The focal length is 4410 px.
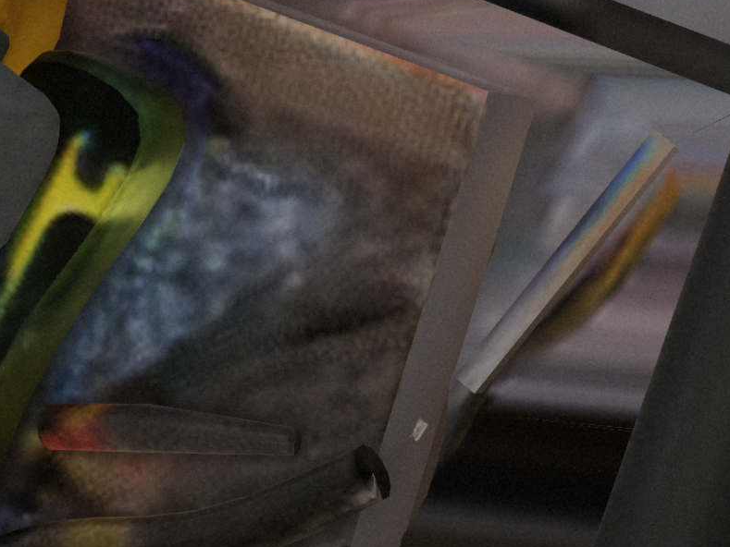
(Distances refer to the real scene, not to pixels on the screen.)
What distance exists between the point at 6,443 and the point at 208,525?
6.5cm

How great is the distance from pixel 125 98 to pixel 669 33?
0.180 meters

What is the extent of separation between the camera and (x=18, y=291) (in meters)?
0.965

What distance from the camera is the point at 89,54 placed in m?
0.965

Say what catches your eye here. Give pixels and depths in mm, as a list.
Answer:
- dark grey cylinder (711, 400): 797 mm

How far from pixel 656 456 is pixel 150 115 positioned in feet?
0.625

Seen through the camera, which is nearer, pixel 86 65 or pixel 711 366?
pixel 711 366

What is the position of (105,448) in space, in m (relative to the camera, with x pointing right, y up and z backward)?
(-0.057, -0.038, -0.960)

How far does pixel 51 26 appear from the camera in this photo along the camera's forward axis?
0.973 meters

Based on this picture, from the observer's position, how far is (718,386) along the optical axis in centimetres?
79.6

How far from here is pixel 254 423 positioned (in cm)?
94.4

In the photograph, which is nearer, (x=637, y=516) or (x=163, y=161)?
(x=637, y=516)

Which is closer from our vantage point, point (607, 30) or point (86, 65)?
point (607, 30)

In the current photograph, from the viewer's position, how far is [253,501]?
3.064 feet

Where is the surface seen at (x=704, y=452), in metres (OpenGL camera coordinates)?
(0.061, -0.032, -0.797)

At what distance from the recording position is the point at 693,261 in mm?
807

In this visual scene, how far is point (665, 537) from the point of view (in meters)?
0.800
